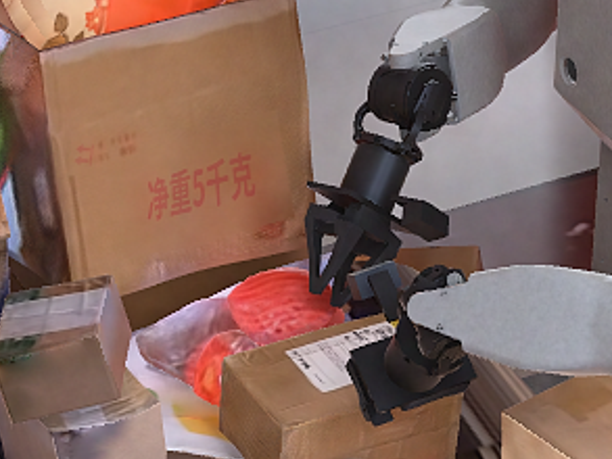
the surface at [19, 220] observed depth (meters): 3.21
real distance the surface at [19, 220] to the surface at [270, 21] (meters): 0.33
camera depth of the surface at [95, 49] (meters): 3.05
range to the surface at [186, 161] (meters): 3.13
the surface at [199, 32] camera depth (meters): 3.10
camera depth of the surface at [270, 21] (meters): 3.14
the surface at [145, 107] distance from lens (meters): 3.10
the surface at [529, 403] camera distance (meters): 2.89
